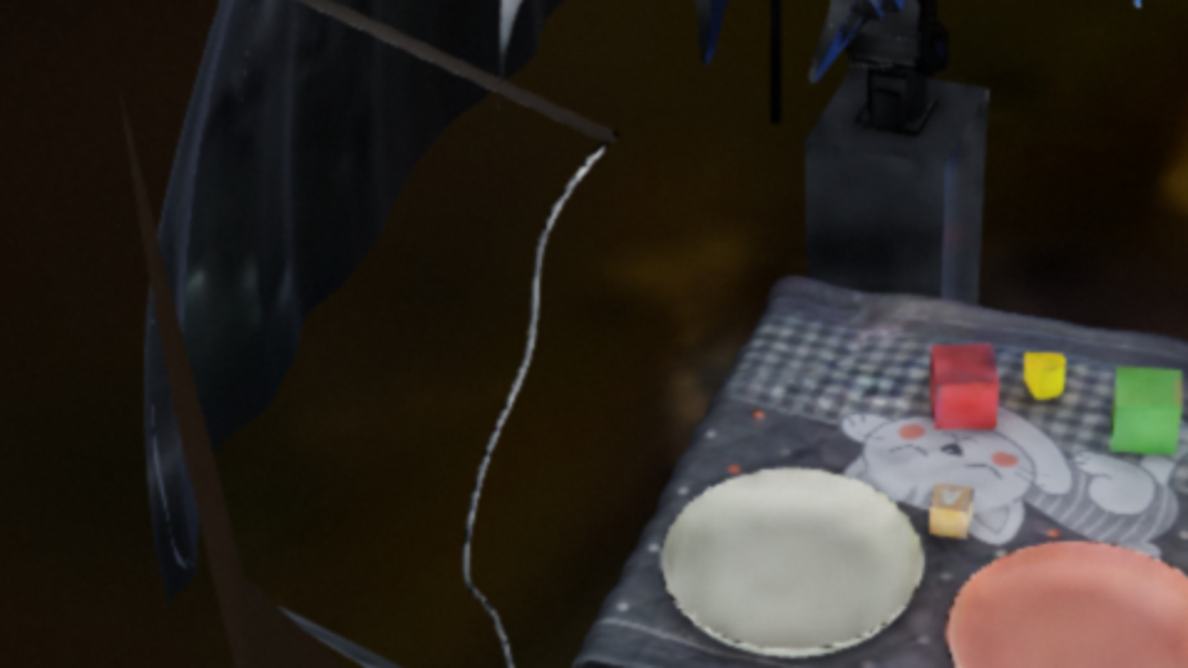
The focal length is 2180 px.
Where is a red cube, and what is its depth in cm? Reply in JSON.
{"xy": [958, 371], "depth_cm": 176.6}
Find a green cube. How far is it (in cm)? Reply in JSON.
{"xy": [1151, 423], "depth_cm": 171.6}
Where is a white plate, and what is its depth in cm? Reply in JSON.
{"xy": [761, 587], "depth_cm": 167.6}
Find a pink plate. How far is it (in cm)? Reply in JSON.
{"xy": [1055, 619], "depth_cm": 161.6}
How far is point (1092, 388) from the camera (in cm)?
180.5
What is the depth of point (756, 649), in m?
1.600
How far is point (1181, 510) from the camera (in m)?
1.690
